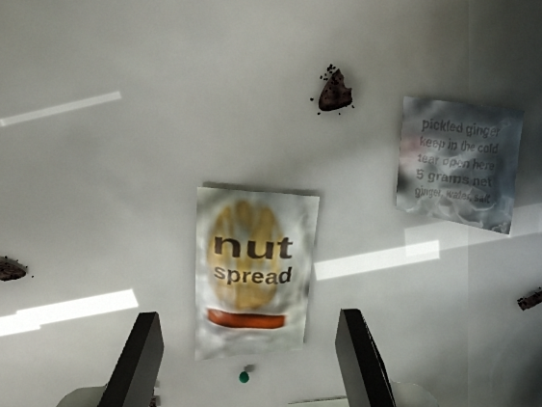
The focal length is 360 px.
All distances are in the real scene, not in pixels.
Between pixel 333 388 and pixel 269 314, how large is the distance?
65mm

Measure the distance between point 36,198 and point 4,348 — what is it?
89 millimetres

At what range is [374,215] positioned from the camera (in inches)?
6.12

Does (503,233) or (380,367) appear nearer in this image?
(380,367)

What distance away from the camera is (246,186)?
14.9 centimetres

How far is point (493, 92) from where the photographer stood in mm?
139

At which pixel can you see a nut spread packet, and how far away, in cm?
[271, 280], 15.6 cm

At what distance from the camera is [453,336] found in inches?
7.11

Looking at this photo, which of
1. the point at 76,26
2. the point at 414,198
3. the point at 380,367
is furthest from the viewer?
the point at 414,198

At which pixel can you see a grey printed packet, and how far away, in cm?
[465,163], 14.6 cm

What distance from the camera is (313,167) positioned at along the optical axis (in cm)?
14.7

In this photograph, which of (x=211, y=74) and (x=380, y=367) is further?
(x=211, y=74)

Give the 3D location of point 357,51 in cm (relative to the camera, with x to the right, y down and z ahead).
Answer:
(3.1, -5.5, 13.2)

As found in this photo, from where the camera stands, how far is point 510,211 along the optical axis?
155 mm

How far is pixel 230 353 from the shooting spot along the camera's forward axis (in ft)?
0.582

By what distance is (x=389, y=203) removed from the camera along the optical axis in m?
0.154

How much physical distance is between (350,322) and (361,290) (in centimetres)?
5.5

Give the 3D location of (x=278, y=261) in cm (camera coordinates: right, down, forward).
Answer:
(0.3, 2.5, 15.4)
